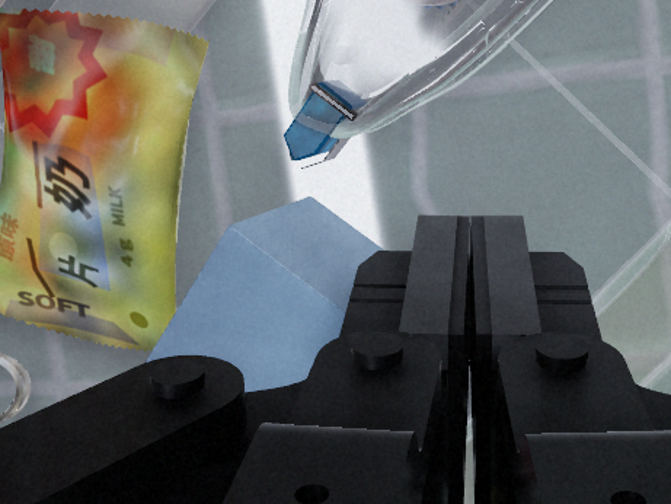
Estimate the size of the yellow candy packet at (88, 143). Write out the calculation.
Real size ≈ 5.8 cm
Endpoints: (65, 334), (104, 17)
Size in the image = √((104 − 65)² + (334 − 17)²) = 319 px
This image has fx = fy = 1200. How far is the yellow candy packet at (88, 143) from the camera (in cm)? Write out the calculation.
Depth = focal length × real size / size in the image = 1200 × 5.8 / 319 = 21.8 cm
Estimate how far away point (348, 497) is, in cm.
8.4
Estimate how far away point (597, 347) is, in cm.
11.6
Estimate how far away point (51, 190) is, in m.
0.20
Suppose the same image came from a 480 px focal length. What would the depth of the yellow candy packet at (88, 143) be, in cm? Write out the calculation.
Depth = focal length × real size / size in the image = 480 × 5.8 / 319 = 8.7 cm
